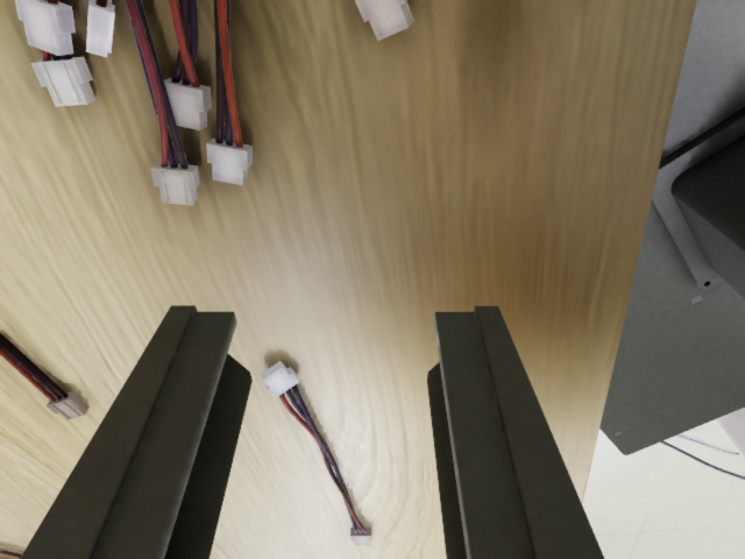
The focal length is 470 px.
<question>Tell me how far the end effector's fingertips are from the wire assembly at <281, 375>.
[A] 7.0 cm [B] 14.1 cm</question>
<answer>A</answer>
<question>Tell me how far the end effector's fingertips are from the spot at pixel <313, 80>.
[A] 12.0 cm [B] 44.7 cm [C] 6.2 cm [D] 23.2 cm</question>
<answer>C</answer>
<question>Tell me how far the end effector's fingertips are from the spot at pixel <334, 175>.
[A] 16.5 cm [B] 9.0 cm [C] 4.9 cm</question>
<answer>C</answer>
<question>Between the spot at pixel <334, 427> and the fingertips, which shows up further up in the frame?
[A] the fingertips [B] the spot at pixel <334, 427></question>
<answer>A</answer>
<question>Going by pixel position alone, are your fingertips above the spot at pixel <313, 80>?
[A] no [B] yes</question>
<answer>A</answer>
